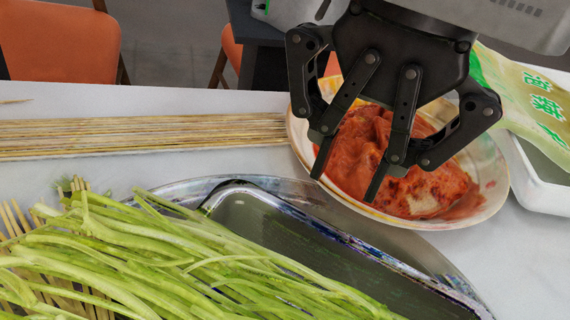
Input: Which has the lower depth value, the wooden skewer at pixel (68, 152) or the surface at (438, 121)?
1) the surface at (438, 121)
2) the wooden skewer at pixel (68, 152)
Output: 2
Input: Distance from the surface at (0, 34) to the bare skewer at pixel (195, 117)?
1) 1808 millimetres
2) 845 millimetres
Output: 2
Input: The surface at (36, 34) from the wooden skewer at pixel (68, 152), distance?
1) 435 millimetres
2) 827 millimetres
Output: 2
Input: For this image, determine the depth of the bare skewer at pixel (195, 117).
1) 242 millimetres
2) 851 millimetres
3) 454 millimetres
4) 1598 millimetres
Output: 3
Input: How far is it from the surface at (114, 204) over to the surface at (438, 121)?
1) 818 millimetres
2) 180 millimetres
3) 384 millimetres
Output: 3
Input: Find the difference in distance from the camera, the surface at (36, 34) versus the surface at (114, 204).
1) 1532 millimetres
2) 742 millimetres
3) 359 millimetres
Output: 2
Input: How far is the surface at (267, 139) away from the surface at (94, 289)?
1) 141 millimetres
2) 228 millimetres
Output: 2
